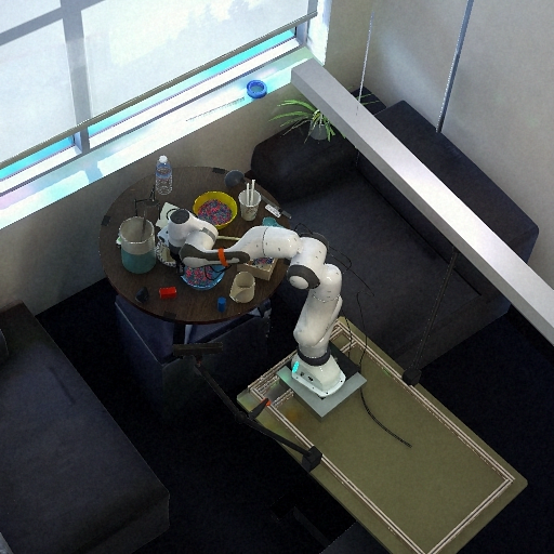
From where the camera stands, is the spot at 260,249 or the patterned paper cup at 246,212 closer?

the spot at 260,249

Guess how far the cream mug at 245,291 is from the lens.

4.37 m

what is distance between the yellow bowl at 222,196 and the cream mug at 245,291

0.49 m

